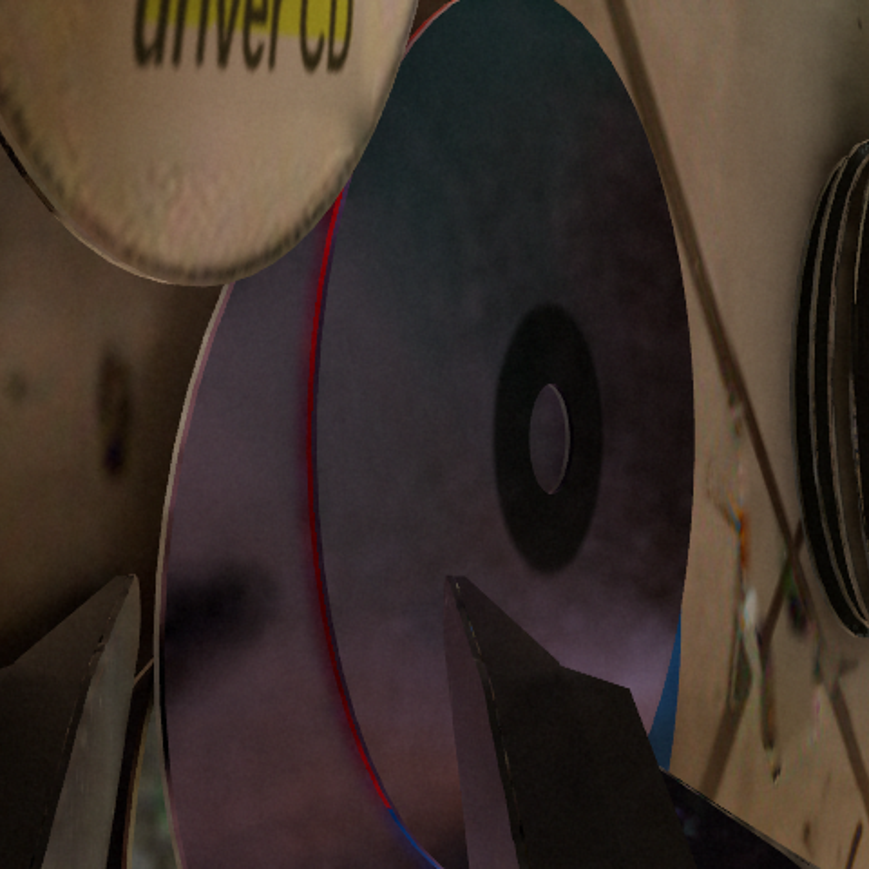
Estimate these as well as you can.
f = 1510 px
Project the fingertip-to-spot at (352,203) vector onto the approach axis: how long is it? (in inches)
0.8
my fingertips and the spot at (592,250): how far apart? (in inches)
3.4
I want to know the distance between the gripper fingertips and the spot at (851,207). (in inches)
9.0
If I want the fingers aimed exactly at the spot at (352,203), how do I shift them without going forward? (in inches) Count left and up as positive.
-0.3, 1.5
